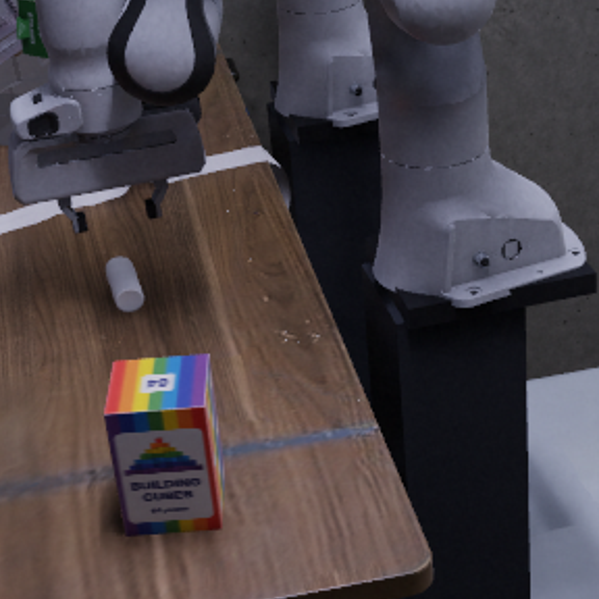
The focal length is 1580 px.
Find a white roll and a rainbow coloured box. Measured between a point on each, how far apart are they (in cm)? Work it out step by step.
White roll: pixel (123, 279), depth: about 168.5 cm
Rainbow coloured box: pixel (181, 471), depth: about 131.0 cm
Offset across the image: about 19.6 cm
Depth offset = 168.5 - 131.0 = 37.5 cm
Distance = sqrt(offset across the image^2 + depth offset^2) = sqrt(19.6^2 + 37.5^2) = 42.3 cm
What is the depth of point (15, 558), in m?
1.331
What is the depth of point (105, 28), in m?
1.518
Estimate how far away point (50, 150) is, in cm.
158.7
